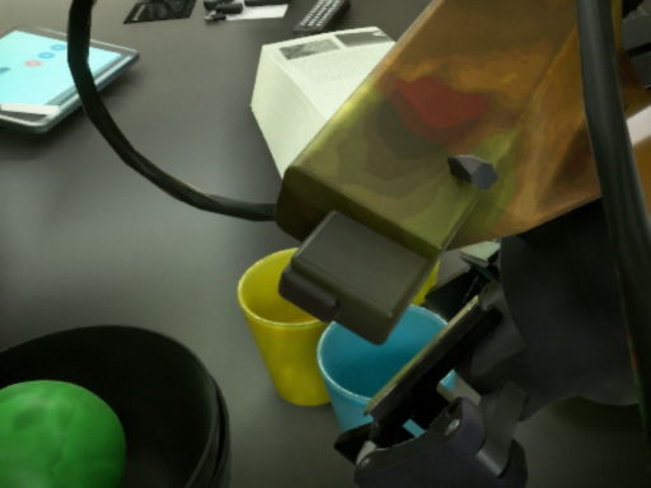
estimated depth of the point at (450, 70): 159 millimetres
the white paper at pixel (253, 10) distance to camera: 1189 millimetres
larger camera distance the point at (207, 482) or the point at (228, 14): the point at (228, 14)
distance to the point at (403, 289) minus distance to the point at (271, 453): -302 millimetres
